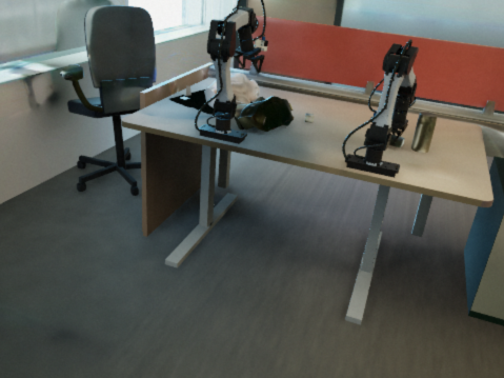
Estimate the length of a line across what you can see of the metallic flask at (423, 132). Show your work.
Real size: about 17.0 cm
Edges: (419, 152), (429, 112)
Apparent size = sqrt((429 - 419)^2 + (152 - 112)^2) = 41 px
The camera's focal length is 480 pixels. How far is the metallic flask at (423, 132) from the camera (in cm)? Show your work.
Distance from the camera = focal length * real size / apparent size = 480 * 17.0 / 41 = 199.0 cm
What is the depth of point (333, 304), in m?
2.21
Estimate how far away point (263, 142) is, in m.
1.97
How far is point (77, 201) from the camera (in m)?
2.87
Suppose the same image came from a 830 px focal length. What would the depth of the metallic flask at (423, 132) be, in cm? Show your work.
Distance from the camera = focal length * real size / apparent size = 830 * 17.0 / 41 = 344.1 cm
